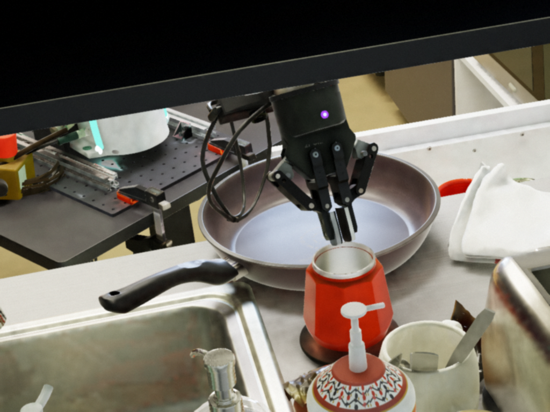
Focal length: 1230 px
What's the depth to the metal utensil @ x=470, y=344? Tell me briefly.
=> 45.0 in.
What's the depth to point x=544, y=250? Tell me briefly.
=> 48.0 in.
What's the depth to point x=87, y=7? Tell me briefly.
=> 30.8 in.
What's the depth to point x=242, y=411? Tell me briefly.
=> 43.7 in.
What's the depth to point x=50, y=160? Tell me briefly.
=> 84.2 in.
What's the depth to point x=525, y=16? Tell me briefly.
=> 33.3 in.
